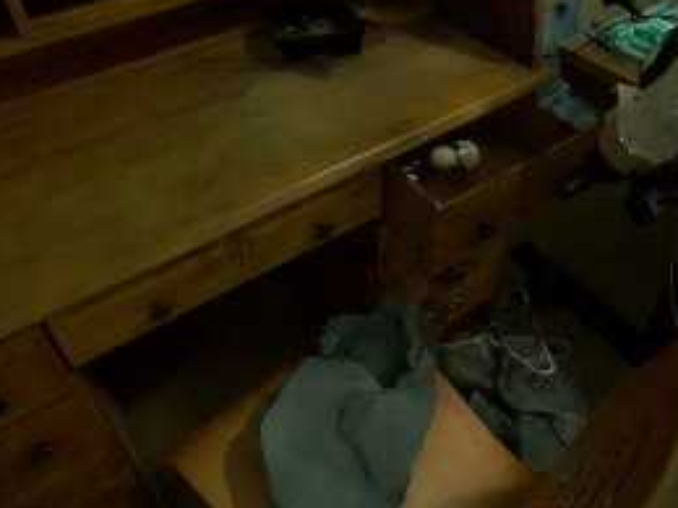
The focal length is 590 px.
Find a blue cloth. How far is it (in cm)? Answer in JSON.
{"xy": [371, 418], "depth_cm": 85.5}
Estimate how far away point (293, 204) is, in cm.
87.8
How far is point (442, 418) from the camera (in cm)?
94.7
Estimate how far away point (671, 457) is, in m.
0.501
